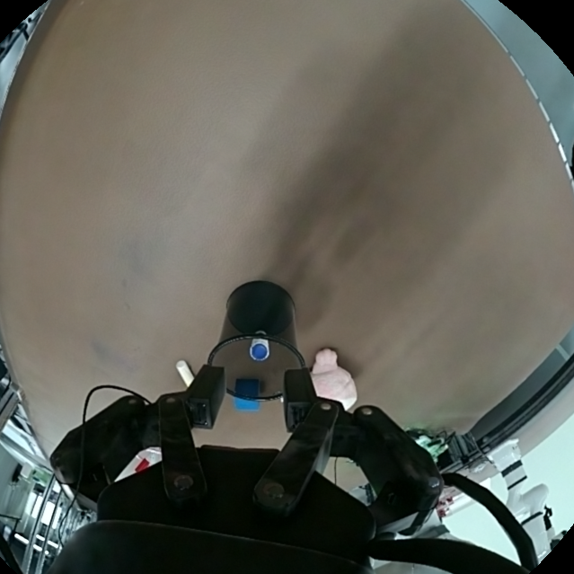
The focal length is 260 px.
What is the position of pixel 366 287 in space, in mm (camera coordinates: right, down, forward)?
(94, 1, 296)

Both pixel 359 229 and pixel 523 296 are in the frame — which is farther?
pixel 523 296

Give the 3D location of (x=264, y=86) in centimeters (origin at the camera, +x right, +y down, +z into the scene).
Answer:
(-1.8, -18.4, 18.7)

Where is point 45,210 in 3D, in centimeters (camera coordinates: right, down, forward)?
(-30.7, -10.5, 21.8)

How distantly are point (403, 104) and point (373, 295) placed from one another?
0.219 meters

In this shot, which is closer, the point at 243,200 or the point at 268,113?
the point at 268,113

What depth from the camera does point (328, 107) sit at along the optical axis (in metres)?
0.199

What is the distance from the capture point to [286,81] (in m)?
0.185

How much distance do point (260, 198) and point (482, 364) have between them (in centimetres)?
49.7

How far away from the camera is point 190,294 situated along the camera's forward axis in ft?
0.953

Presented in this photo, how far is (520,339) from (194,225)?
0.610 meters

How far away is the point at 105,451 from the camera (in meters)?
0.069

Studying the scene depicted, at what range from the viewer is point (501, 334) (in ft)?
1.169

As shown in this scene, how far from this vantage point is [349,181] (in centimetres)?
23.6

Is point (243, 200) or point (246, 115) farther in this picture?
point (243, 200)

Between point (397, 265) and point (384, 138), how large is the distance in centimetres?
14.2

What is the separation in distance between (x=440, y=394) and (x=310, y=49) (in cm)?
57.9

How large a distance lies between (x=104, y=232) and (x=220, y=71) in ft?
0.704

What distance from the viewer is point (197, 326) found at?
31.4cm

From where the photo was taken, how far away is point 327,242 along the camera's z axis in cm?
26.8

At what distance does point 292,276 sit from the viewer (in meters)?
0.285
